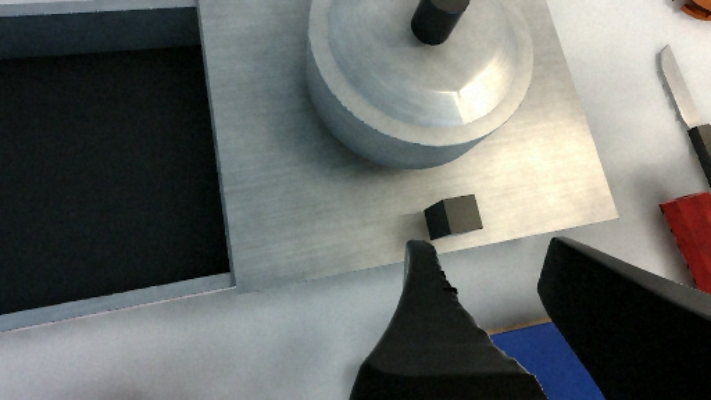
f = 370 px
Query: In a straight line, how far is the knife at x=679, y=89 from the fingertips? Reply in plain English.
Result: The gap is 26.0 centimetres.
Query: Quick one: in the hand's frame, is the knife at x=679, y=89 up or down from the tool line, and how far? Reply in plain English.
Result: The up/down offset of the knife at x=679, y=89 from the tool axis, in the tool frame, is 3.5 centimetres up.
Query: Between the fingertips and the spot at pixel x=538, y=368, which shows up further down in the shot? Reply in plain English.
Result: The spot at pixel x=538, y=368 is further down in the shot.
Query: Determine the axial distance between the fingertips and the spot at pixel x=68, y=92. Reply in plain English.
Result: That'd be 9.1 centimetres.
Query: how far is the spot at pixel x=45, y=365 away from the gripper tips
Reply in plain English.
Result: Looks like 20.0 centimetres.
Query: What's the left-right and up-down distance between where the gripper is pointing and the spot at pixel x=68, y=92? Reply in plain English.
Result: Shift 18.0 centimetres to the left and 4.3 centimetres up.
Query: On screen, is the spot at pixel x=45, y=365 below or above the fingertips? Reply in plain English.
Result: The spot at pixel x=45, y=365 appears below the fingertips in the picture.
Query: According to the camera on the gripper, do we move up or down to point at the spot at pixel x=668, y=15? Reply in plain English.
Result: Up, in the image.
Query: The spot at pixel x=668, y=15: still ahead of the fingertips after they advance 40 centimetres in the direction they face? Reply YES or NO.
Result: NO.
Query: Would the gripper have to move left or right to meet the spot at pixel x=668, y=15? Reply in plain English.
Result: Right.
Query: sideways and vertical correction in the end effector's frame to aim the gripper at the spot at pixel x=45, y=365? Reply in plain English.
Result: To line the gripper up with the spot at pixel x=45, y=365 in its own frame, it should move 18.4 centimetres to the left and 7.3 centimetres down.
